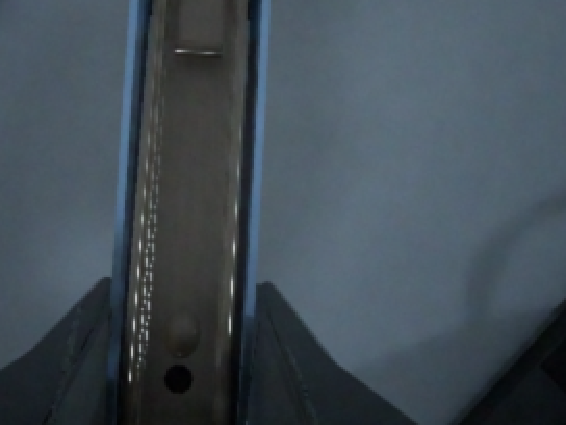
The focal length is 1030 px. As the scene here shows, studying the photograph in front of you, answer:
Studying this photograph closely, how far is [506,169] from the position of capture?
1.176 ft

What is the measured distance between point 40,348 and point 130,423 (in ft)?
0.065

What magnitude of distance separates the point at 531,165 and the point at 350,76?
0.073m

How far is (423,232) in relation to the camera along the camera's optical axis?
35.4cm

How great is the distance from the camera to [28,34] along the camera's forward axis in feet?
1.017

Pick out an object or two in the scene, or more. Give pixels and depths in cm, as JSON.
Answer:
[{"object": "light blue stapler", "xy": [223, 28], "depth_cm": 14.5}]

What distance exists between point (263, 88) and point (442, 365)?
24.4 cm

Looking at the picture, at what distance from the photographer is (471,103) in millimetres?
352

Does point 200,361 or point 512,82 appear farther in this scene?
point 512,82

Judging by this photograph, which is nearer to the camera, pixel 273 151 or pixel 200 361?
pixel 200 361

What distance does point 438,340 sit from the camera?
1.183 feet

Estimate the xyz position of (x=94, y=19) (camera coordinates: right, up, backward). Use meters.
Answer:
(-0.058, 0.060, -0.315)

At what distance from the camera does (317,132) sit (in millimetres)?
339

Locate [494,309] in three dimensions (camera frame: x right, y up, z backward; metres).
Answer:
(0.073, -0.033, -0.365)

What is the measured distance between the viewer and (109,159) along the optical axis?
0.322m

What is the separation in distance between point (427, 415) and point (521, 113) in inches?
4.28

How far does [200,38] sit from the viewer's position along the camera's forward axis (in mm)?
142
